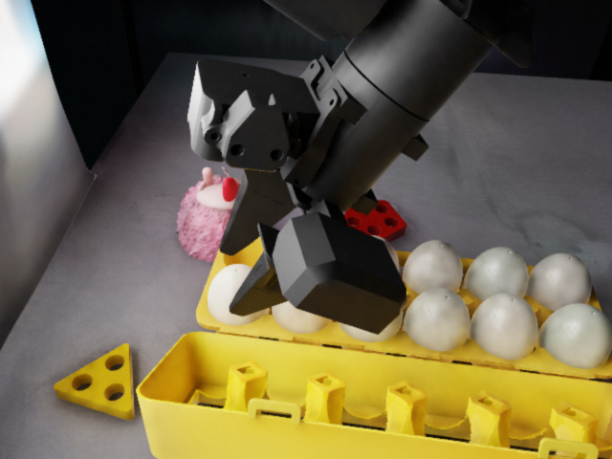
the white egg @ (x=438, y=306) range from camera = 33.8 cm
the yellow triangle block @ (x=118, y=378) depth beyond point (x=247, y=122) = 10.8 cm
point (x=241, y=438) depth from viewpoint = 26.3 cm
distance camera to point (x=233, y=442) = 26.4 cm
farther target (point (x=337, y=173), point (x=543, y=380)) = point (x=543, y=380)
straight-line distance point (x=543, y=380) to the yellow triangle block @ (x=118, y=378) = 25.9 cm
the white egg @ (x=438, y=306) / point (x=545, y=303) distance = 8.9 cm
